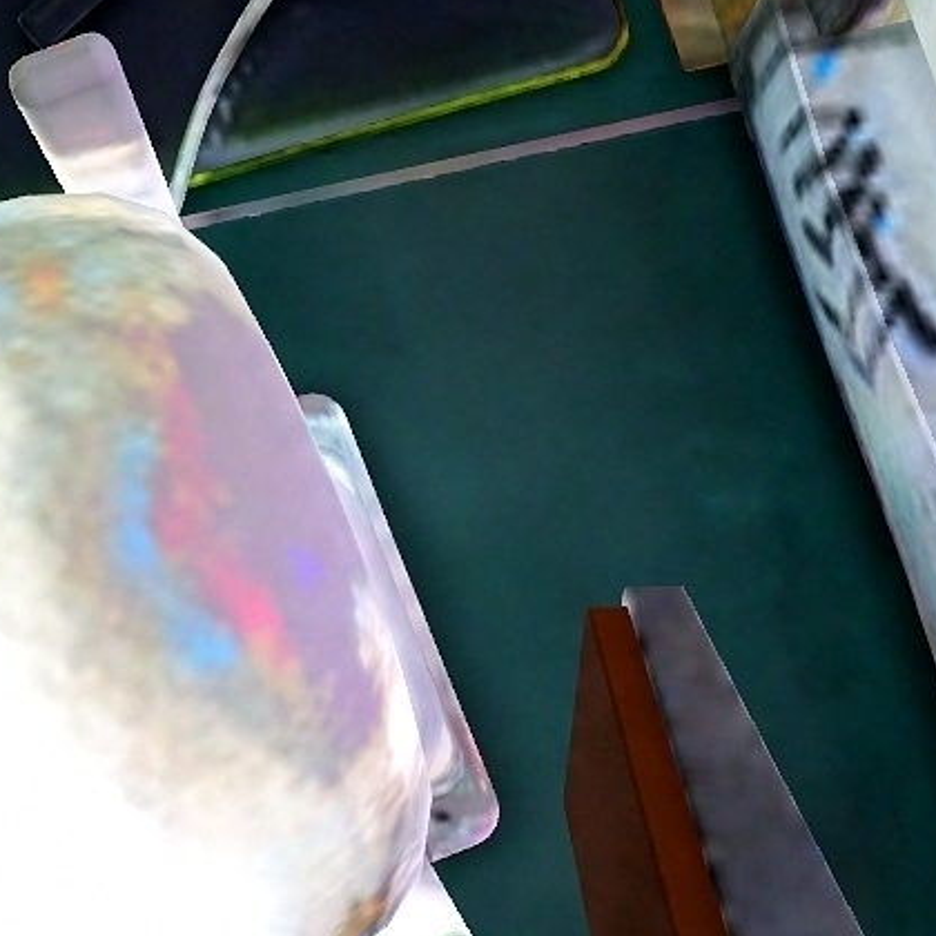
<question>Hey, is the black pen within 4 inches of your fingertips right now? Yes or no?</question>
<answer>no</answer>
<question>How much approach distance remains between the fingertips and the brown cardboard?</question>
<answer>9.3 inches</answer>
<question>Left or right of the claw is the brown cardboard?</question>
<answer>right</answer>
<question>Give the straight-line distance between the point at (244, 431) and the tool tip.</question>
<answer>1.2 inches</answer>
